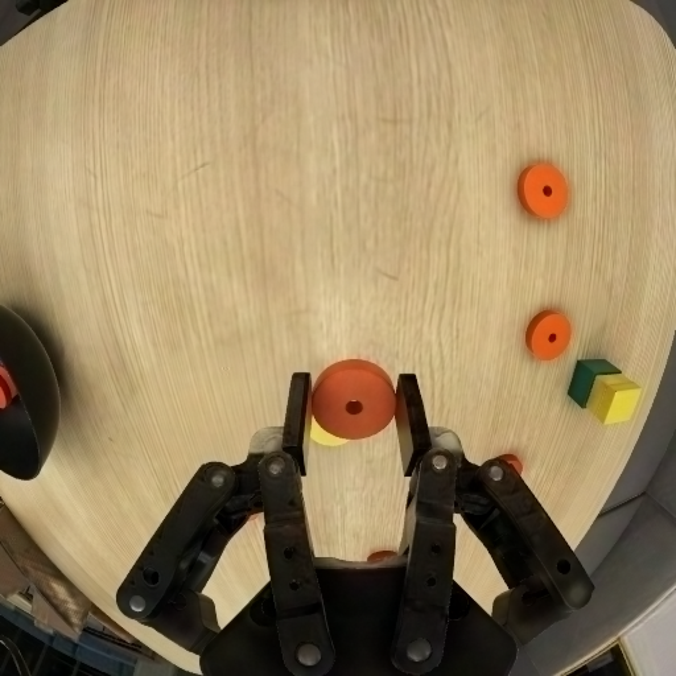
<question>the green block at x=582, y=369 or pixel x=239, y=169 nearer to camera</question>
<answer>Pixel x=239, y=169 is nearer the lens.</answer>
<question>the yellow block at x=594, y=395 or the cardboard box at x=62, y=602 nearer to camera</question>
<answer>The yellow block is nearer the lens.</answer>
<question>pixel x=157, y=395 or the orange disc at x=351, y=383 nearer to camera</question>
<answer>The orange disc at x=351, y=383 is nearer the lens.</answer>
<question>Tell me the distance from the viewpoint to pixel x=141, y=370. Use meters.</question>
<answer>It's roughly 0.226 meters from the lens.</answer>
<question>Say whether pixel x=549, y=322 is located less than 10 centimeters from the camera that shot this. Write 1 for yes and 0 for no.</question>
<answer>0</answer>
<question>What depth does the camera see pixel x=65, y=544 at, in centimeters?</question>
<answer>Its depth is about 34.8 centimeters.</answer>
